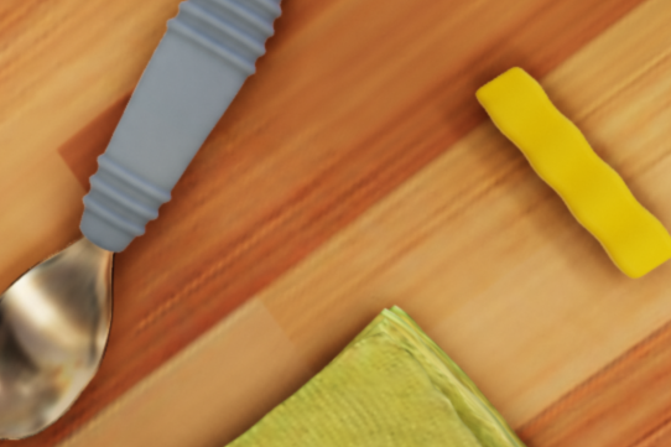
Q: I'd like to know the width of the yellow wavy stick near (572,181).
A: The yellow wavy stick near (572,181) is approximately 0.011 m in width.
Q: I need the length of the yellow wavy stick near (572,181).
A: Taking its longest dimension, the yellow wavy stick near (572,181) measures about 0.052 m.
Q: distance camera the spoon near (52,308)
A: From the lens, the spoon near (52,308) is about 0.229 m away.
